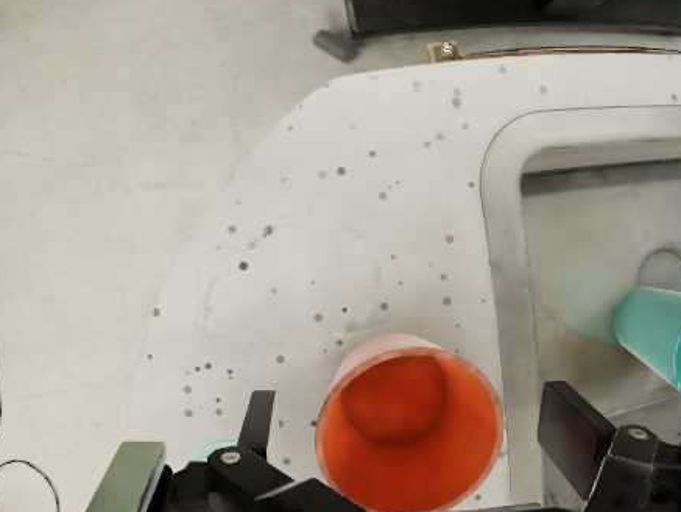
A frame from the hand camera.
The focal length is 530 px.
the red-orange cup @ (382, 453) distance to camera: 18.2 cm.
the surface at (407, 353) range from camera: 14.5 cm.
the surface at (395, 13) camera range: 65.4 cm.
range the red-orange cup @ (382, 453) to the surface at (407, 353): 5.8 cm.
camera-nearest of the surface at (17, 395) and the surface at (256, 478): The surface at (256, 478).
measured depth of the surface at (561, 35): 72.2 cm.
